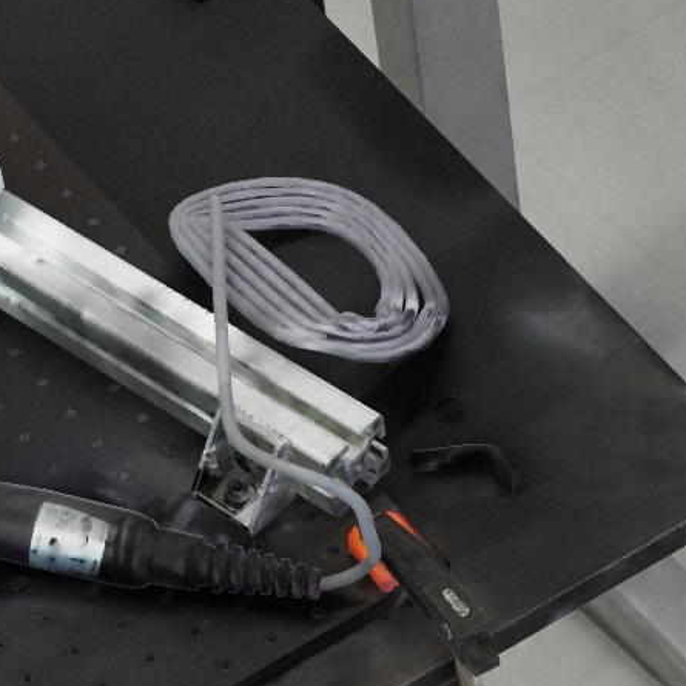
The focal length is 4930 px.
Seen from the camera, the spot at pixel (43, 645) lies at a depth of two hundred twenty-six centimetres.
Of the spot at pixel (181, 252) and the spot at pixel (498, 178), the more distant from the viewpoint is the spot at pixel (498, 178).
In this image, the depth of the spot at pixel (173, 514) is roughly two hundred thirty-one centimetres.
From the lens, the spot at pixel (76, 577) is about two hundred twenty-nine centimetres away.
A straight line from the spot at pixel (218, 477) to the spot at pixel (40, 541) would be nine centimetres long.
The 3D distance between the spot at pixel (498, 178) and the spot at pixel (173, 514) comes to seventy-eight centimetres.
